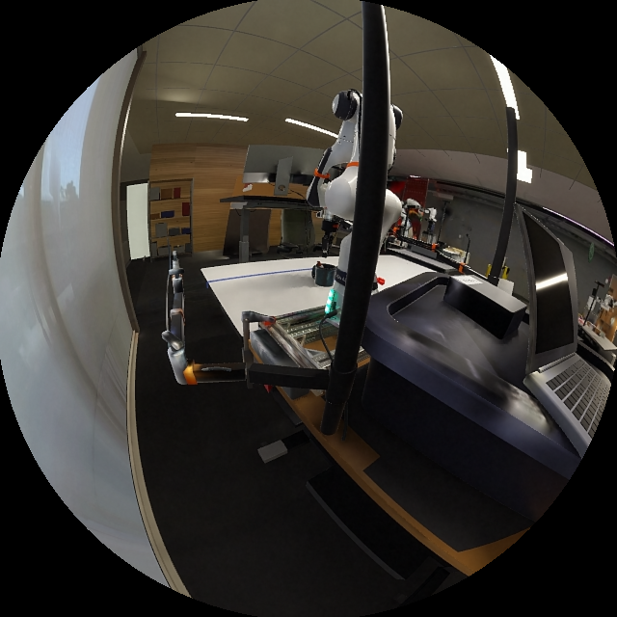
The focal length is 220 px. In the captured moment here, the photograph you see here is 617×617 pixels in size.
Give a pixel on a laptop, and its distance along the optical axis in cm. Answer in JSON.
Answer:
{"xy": [549, 308], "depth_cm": 15.3}

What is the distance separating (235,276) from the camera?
105.4cm

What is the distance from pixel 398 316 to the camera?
0.32 meters

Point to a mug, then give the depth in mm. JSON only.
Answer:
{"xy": [324, 279], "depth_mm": 1005}

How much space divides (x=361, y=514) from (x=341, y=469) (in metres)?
0.22

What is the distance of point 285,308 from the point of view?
2.584 feet

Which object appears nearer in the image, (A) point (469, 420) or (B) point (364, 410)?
(A) point (469, 420)

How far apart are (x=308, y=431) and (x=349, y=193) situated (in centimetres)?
101.3

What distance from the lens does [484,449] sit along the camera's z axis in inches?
7.05

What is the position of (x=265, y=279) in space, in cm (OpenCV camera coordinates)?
(-21.3, -14.6, 105.0)

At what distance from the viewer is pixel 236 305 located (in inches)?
30.26

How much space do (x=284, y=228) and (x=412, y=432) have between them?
2.31 metres

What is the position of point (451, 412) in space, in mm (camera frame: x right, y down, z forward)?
(190, 138, 219)

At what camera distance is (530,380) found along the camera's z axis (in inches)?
5.50

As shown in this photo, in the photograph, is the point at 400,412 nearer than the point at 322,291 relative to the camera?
Yes

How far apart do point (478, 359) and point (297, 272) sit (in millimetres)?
1054

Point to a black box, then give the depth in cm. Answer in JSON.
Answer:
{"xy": [465, 294], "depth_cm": 32.4}

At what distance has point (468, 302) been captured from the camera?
0.32 meters

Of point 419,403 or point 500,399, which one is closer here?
point 500,399

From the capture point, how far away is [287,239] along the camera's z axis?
2.32 meters
